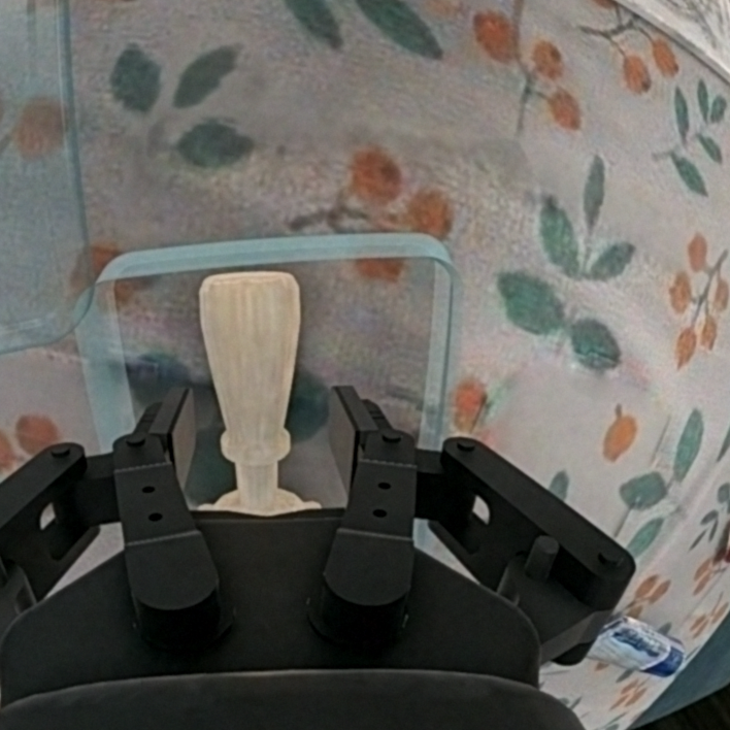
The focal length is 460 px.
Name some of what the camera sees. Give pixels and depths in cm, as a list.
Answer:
- light blue plastic box (445, 323): 17.3 cm
- beige wooden toy (245, 305): 12.4 cm

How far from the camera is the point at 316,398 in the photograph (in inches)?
6.79

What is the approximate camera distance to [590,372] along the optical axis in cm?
20.1

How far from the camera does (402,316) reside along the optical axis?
17.1cm

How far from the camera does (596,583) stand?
2.77 inches

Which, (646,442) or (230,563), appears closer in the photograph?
(230,563)

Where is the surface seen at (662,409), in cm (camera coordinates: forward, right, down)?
(22.3, 16.7, 2.2)

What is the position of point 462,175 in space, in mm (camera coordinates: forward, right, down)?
(162, 39, -69)

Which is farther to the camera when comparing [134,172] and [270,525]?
[134,172]

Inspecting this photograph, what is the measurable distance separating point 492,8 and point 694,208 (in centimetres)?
14.0

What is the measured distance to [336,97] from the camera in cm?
14.4

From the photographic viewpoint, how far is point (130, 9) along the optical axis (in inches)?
4.54

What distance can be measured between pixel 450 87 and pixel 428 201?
0.046 m

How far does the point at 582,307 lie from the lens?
190 mm

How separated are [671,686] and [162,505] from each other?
645 mm

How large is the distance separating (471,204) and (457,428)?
0.089 m

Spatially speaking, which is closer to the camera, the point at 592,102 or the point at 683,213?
the point at 592,102

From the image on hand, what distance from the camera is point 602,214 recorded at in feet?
0.594
